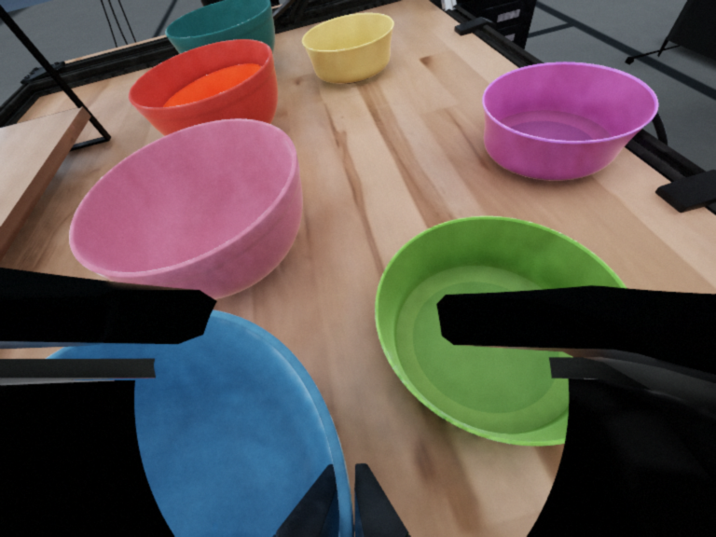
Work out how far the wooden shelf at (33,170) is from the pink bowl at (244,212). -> ~223 mm
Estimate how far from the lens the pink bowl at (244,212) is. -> ~272 mm
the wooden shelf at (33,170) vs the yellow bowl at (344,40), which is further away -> the yellow bowl
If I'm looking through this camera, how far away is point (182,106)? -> ~266 mm
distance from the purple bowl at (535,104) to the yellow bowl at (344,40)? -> ~293 mm
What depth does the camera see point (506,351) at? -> ~175 mm
